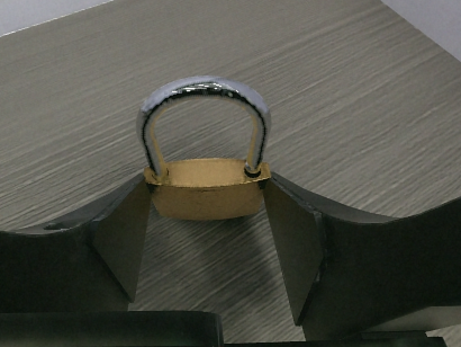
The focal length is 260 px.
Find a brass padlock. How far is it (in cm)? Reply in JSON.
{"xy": [206, 202], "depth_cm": 14.7}
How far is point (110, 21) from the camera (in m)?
0.264
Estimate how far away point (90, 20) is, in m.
0.264
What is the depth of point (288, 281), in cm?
11.3
